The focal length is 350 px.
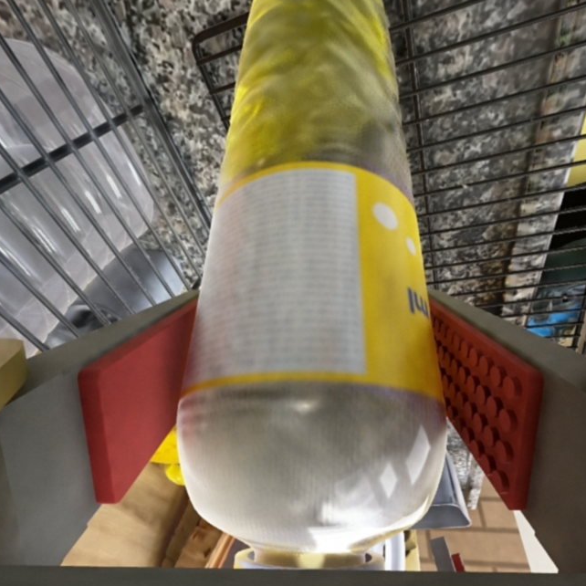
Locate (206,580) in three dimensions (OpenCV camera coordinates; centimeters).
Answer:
(-0.5, 1.6, 1.9)

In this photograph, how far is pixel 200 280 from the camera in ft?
1.171

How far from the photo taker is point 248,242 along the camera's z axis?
7.4 centimetres

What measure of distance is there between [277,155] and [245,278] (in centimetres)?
3.2

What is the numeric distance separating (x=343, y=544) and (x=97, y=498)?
0.128 ft

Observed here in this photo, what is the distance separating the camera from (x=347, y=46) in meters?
0.104

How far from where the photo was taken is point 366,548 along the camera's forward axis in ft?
0.204

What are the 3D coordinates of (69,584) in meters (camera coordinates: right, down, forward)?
(-0.012, 0.016, 0.019)

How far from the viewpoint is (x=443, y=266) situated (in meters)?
0.347

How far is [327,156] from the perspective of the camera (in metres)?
0.080

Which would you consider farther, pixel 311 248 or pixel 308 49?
pixel 308 49

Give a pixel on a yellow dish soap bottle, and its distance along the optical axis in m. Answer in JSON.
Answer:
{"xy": [308, 409], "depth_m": 0.054}

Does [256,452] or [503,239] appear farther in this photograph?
[503,239]

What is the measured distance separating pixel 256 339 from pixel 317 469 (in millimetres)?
23

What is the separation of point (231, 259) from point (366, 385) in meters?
0.038

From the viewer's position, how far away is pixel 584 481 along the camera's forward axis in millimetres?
37

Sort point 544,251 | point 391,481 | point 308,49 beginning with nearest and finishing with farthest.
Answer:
point 391,481, point 308,49, point 544,251

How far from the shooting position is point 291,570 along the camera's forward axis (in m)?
0.019
